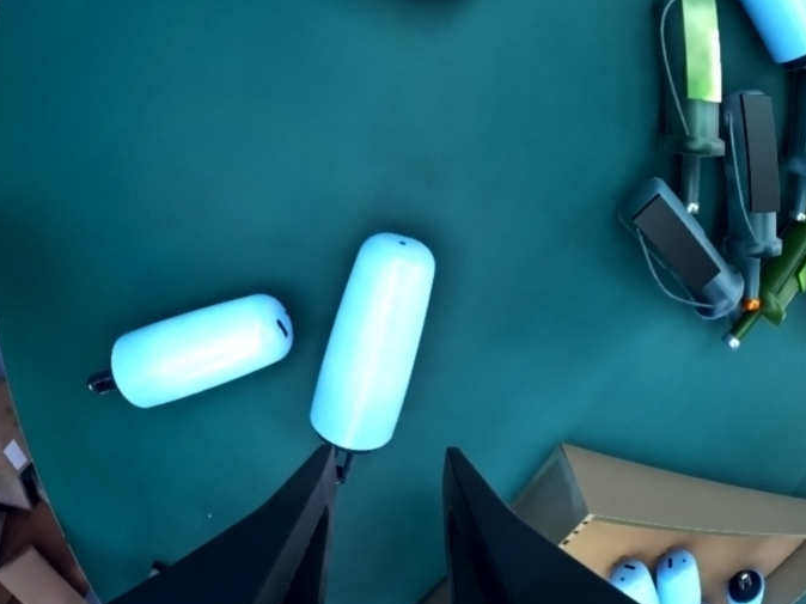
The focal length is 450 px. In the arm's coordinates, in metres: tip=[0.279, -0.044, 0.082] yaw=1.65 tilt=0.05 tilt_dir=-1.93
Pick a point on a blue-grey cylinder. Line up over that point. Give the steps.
Blue-grey cylinder: pixel (651, 226)
Where the gripper would land: (402, 333)
Gap right in the picture ≈ 0.099 m
Gap up in the picture ≈ 0.045 m
Picture right, in the arm's axes = (cos(yaw), sin(yaw)) = (cos(1.65), sin(1.65)) = (-0.079, 0.997)
Picture up, in the arm's axes = (-sin(yaw), cos(yaw)) = (-0.997, -0.079)
Move = gap right × picture right + gap up × picture up = 0.099 × (-0.079, 0.997) + 0.045 × (-0.997, -0.079) = (-0.053, 0.095) m
Target = tip + move = (0.279, -0.044) + (-0.053, 0.095) = (0.226, 0.051) m
Length of the move = √((-0.053)² + 0.095²) = 0.109 m
Already lined up (within 0.02 m)? 0.109 ≥ 0.02, so no
